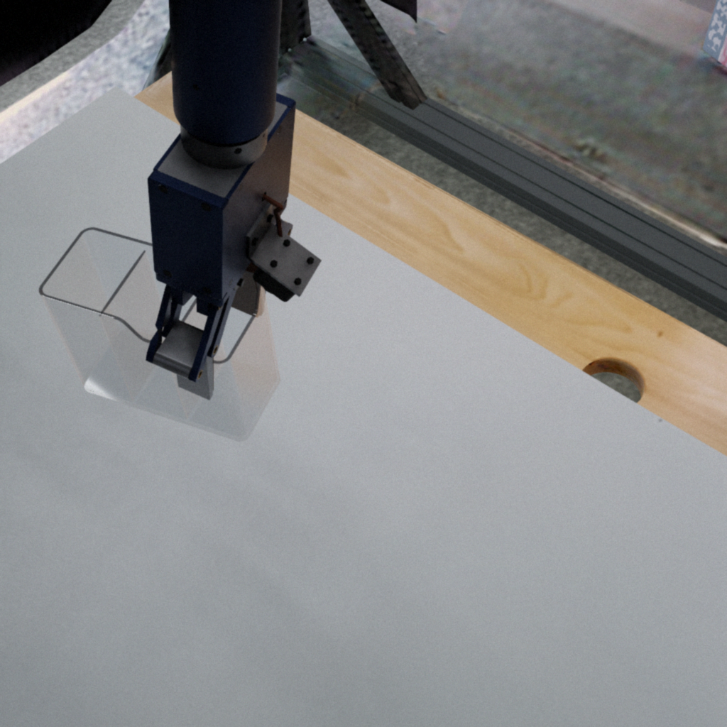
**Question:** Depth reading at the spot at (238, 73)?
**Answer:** 48.9 centimetres

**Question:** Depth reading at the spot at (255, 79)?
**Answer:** 49.7 centimetres

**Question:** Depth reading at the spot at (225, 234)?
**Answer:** 55.1 centimetres

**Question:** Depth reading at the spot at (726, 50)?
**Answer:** 202.4 centimetres

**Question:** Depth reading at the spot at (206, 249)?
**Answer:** 56.1 centimetres

